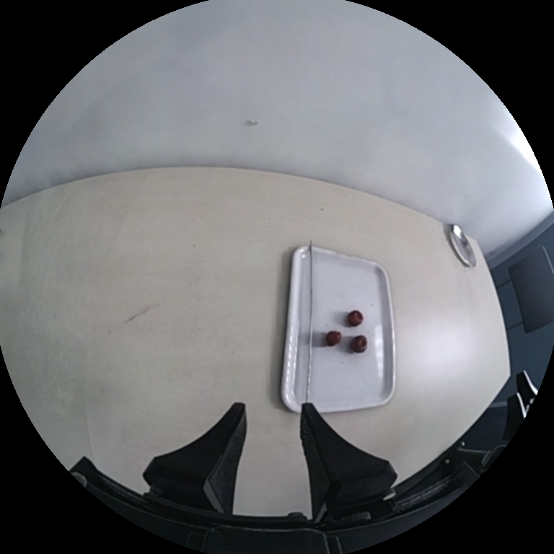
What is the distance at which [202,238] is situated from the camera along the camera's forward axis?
1.007 ft

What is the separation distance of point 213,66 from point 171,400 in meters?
0.521

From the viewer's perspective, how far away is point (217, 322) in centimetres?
25.6

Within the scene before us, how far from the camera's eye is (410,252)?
1.351 ft

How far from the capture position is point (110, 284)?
237 mm

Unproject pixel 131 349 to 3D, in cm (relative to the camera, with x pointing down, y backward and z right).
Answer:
(10.1, -21.0, -20.4)

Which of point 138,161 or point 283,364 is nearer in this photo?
point 283,364

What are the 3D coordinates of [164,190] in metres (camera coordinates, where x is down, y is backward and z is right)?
(-0.180, -0.337, -0.234)

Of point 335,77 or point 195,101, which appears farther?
point 195,101

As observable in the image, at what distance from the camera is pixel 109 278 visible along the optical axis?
24.0cm

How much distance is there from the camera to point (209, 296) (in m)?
0.269

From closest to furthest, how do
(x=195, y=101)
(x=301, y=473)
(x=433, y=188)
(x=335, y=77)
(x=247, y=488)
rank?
(x=247, y=488) → (x=301, y=473) → (x=335, y=77) → (x=195, y=101) → (x=433, y=188)

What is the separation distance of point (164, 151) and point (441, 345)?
0.769m

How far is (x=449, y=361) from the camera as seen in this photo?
30.5 centimetres

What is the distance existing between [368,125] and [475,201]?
22.08 inches

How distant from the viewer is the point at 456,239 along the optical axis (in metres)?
0.541

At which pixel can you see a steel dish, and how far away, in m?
(456, 232), 0.557 m

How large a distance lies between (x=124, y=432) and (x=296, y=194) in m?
0.535
